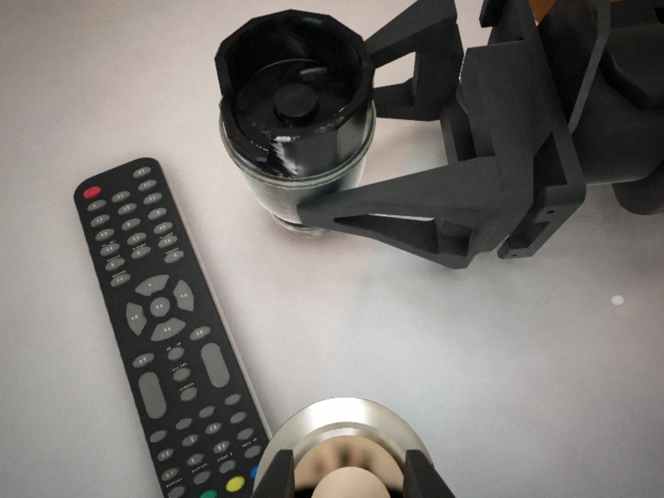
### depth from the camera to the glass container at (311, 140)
14.6 cm

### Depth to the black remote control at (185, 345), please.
20.2 cm

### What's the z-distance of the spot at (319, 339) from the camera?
22.0 cm

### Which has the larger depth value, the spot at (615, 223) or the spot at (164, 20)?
the spot at (164, 20)

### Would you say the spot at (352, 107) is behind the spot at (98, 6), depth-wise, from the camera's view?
no

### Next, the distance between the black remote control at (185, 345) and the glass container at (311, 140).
11.4 cm

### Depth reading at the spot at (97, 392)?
21.2 cm

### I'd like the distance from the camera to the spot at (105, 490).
19.7 cm

